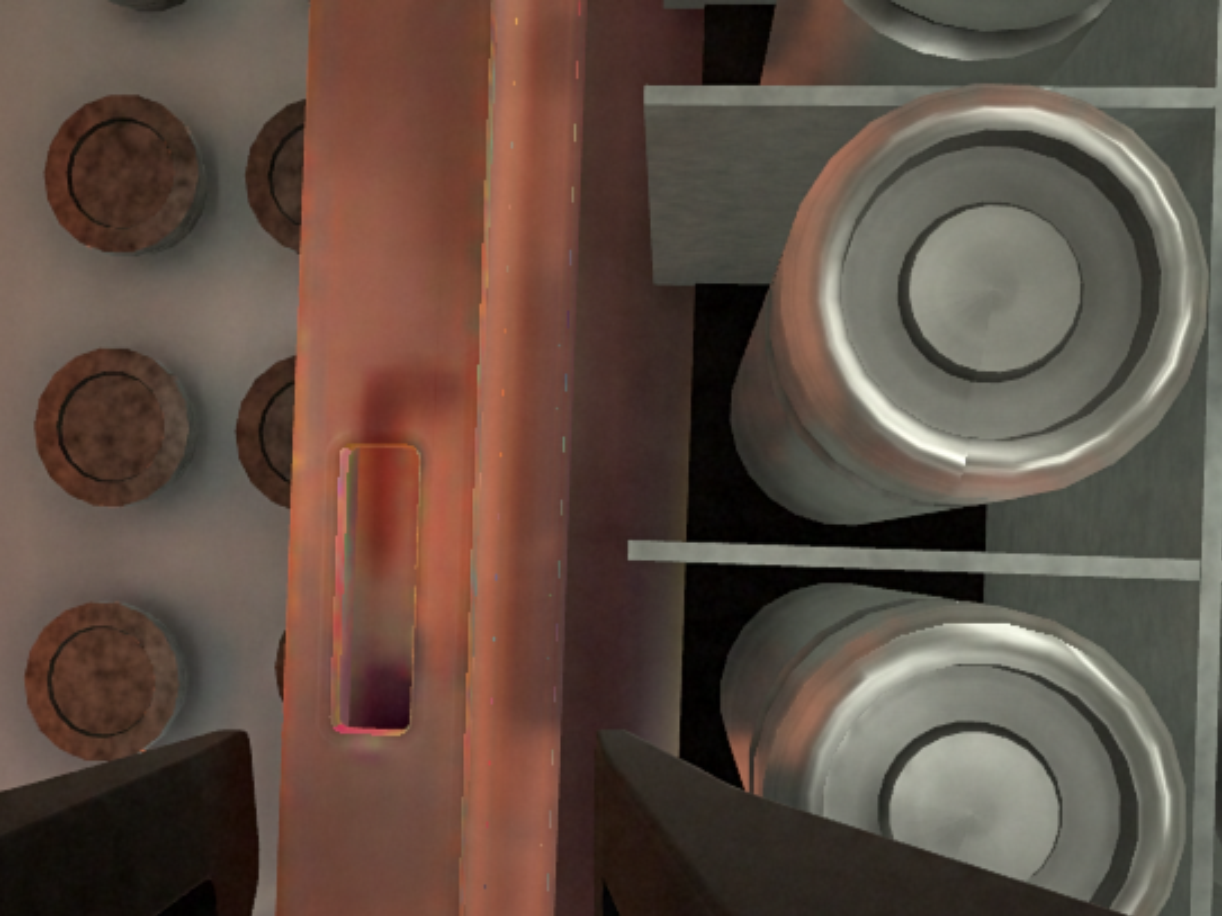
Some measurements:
Question: I need the width of the round cap at (120, 169). Report lengths in mm. Number only.
Answer: 25

